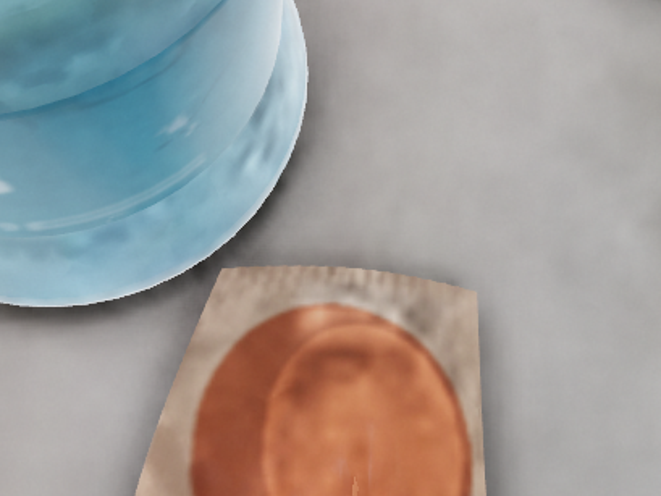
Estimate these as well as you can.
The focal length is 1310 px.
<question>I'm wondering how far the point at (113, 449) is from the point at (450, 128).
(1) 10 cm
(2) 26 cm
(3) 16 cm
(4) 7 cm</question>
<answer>(4)</answer>
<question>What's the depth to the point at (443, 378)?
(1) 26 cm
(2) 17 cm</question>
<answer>(2)</answer>
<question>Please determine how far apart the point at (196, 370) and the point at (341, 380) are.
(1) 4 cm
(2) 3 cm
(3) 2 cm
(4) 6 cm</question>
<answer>(3)</answer>
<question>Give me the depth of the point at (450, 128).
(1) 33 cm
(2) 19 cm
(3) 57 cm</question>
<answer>(2)</answer>
